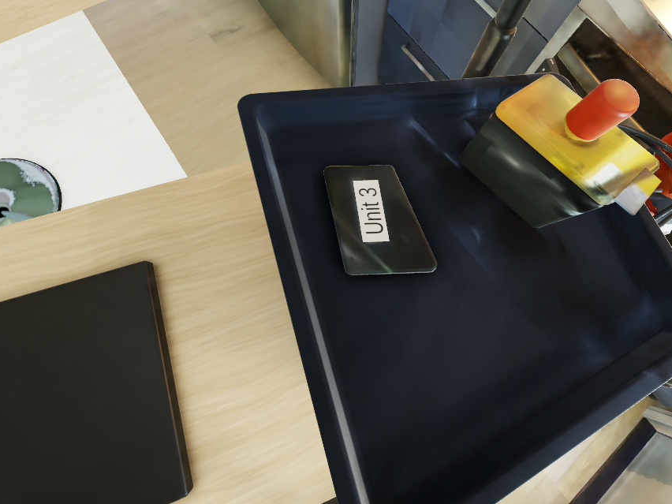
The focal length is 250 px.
the surface at (438,218) camera range: 0.288 m
distance from camera to the surface at (223,208): 0.478 m
sensor-to-surface at (653,84) distance: 0.471 m
